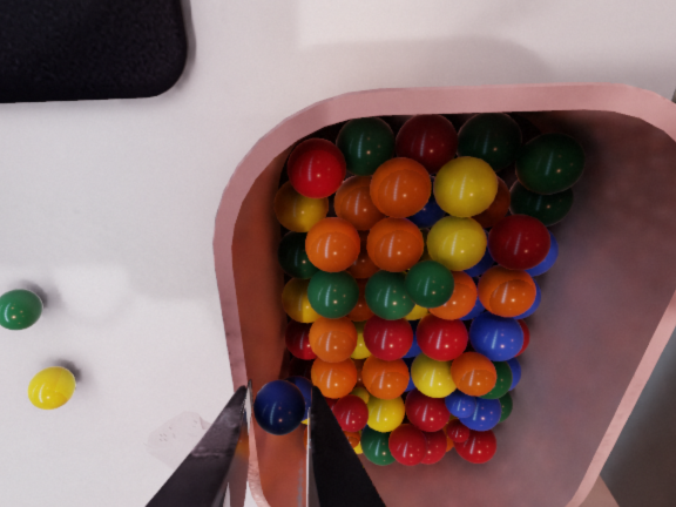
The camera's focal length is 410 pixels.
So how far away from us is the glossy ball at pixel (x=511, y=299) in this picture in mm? About 133 millimeters.
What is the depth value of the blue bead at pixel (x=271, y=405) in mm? Its depth is about 95 millimeters.
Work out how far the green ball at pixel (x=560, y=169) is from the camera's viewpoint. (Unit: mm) Its depth is about 116 millimeters.
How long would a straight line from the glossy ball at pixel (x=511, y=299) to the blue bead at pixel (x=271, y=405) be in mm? That's roughly 82 millimeters.
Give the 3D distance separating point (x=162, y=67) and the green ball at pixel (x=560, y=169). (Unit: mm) Close to 118 millimeters.
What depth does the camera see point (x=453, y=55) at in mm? About 130 millimeters from the camera.
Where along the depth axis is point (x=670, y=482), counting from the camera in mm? 533 millimeters, roughly.
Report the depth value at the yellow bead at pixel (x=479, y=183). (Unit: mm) 115 millimeters.
